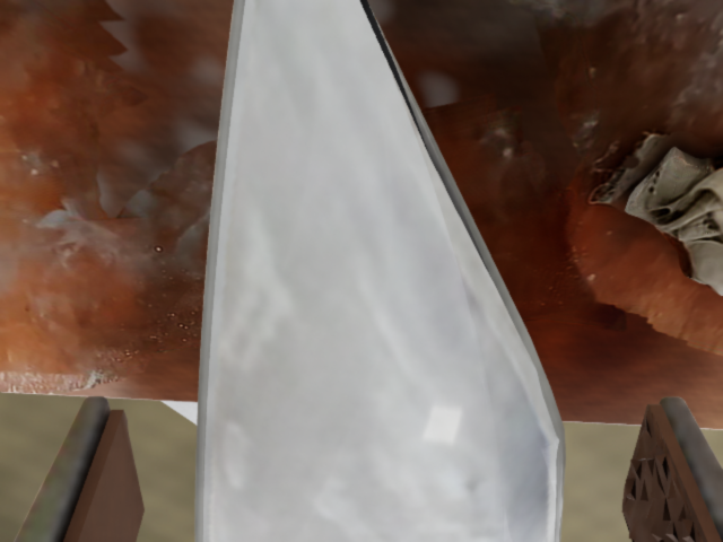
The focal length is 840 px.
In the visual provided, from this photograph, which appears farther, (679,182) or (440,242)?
(679,182)

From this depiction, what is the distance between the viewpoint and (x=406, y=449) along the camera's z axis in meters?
0.137

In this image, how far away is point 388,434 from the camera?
0.445ft

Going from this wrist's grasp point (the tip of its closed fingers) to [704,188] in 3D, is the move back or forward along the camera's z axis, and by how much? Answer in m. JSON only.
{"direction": "forward", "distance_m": 0.285}

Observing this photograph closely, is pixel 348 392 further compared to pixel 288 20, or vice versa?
pixel 348 392

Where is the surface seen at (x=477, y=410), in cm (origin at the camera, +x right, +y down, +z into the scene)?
(1.8, 2.2, 13.1)

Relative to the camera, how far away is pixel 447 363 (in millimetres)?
127

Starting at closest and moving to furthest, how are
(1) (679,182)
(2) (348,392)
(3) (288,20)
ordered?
1. (3) (288,20)
2. (2) (348,392)
3. (1) (679,182)

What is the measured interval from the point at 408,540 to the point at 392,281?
5.4 centimetres

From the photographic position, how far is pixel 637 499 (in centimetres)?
14.1

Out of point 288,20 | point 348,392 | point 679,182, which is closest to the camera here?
point 288,20

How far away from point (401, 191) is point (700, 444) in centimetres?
6.0

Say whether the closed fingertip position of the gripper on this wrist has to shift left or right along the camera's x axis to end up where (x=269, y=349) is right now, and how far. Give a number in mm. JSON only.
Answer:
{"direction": "left", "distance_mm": 18}

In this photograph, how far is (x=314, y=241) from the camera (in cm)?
12.2

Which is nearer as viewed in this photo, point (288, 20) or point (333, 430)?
point (288, 20)

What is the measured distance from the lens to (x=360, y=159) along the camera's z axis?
11.6cm

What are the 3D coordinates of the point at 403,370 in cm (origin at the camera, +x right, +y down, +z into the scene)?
(0.7, 1.5, 12.9)

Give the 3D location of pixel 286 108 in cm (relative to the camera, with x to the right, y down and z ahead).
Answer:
(-1.0, -2.3, 11.6)

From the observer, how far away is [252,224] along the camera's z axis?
125mm

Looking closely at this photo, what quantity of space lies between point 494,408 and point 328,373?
0.027 m

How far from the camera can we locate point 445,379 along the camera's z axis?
12.9cm

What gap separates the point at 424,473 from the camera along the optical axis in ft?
0.456

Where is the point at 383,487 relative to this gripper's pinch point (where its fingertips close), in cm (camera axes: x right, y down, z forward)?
(0.0, 0.5, -0.2)

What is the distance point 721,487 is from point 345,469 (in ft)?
0.192

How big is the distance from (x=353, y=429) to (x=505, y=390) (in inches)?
1.01

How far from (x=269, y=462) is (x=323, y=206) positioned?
5.0 centimetres

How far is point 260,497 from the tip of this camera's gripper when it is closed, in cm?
2.4
